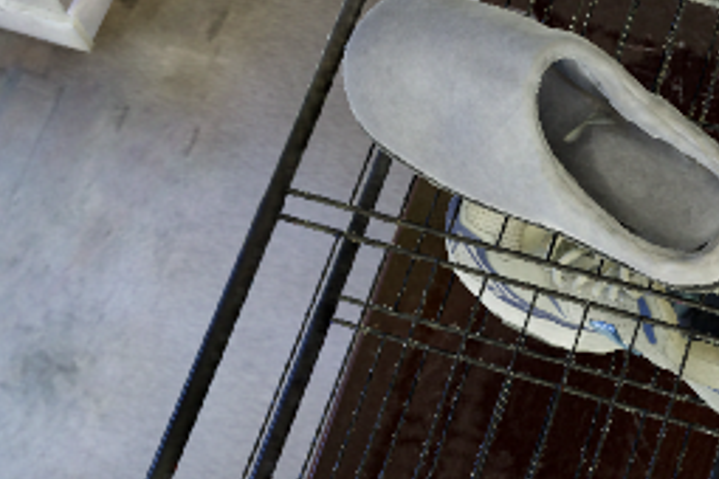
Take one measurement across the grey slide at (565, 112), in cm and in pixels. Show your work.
Physical size ≈ 10.6 cm
Edges: (519, 222), (595, 45)
Apparent size = √((595 - 519)² + (222 - 45)²) = 193 px
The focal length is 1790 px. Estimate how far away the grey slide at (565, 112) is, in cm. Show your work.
Depth = focal length · physical size / apparent size = 1790 · 10.6 / 193 = 98.3 cm
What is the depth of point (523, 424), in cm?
127.8
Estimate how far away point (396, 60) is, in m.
0.99
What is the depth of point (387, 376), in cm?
130.2
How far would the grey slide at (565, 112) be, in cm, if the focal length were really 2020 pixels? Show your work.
Depth = focal length · physical size / apparent size = 2020 · 10.6 / 193 = 110.9 cm
